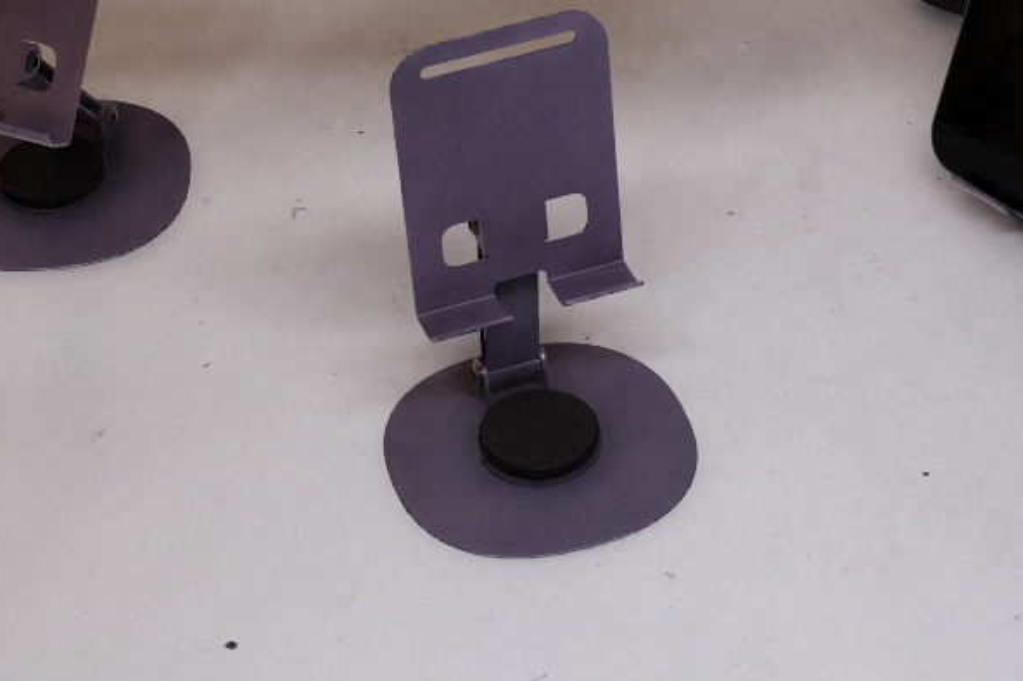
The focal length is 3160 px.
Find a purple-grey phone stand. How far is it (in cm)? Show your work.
Position in the image: (463, 135)
Edges: (449, 40), (563, 553)
Apparent size = √((563 − 449)² + (553 − 40)²) = 526 px
True size ≈ 14.2 cm
Depth = focal length × true size ÷ apparent size = 3160 × 14.2 ÷ 526 = 85.3 cm
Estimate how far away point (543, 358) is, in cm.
86.8
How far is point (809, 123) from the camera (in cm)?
97.0
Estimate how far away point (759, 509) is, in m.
0.841
